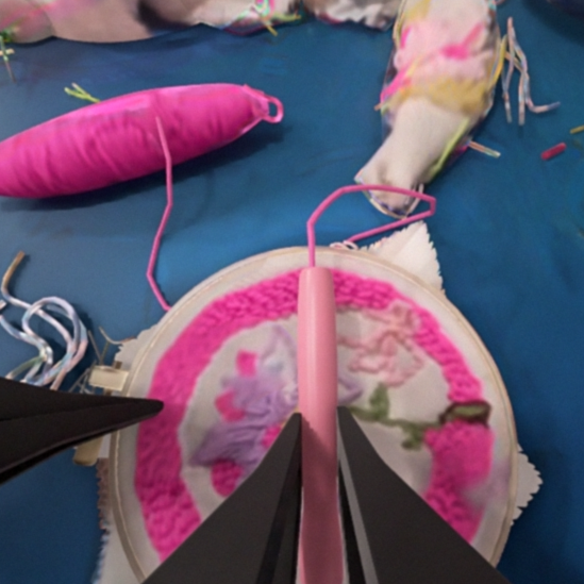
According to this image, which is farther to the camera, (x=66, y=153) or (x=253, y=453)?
(x=66, y=153)

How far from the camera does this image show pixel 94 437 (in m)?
0.126

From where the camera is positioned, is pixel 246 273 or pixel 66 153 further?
pixel 66 153

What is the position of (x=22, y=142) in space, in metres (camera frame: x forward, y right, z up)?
(0.189, -0.135, 0.076)

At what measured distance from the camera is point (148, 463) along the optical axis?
0.136 m

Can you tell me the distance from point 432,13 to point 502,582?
264 millimetres

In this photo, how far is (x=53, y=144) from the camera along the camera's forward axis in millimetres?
187

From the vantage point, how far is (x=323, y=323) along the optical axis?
0.109 m

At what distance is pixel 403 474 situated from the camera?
124 millimetres

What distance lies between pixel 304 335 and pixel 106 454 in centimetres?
10.7

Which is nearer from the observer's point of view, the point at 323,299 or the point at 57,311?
the point at 323,299

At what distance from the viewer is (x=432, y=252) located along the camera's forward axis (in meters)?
0.146

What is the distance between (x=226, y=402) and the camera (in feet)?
0.462

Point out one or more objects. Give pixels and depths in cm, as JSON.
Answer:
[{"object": "pink yarn spool", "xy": [76, 144], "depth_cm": 18.7}, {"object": "pink yarn strand", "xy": [421, 196], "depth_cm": 14.4}, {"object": "pink punch needle", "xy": [321, 466], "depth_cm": 9.8}]

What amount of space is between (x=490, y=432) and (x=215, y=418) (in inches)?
4.33

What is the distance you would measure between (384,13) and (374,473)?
0.302 metres

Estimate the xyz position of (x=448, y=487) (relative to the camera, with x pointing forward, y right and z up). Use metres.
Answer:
(0.119, 0.060, -0.075)

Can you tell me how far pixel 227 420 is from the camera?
5.45 inches
